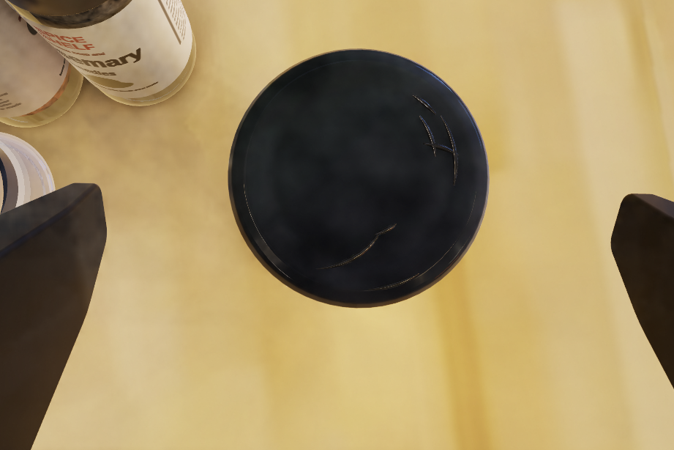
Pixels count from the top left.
By how much should the gripper move forward to bring its tips level with point (76, 395)? -> 9.4 cm.
Give me the side offset to point (76, 395), measured from the fingertips. -> Left by 9.8 cm.
Operator question: is point (168, 250) on the right of the gripper? Write 1 for yes and 0 for no. -> 0
What is the separation between the fingertips and point (355, 105)? -> 3.5 cm.
In the approach direction, what's the distance between the fingertips and point (168, 250)? -> 12.6 cm.
In the gripper's camera frame: up or down to point at point (76, 395)? -> Down.
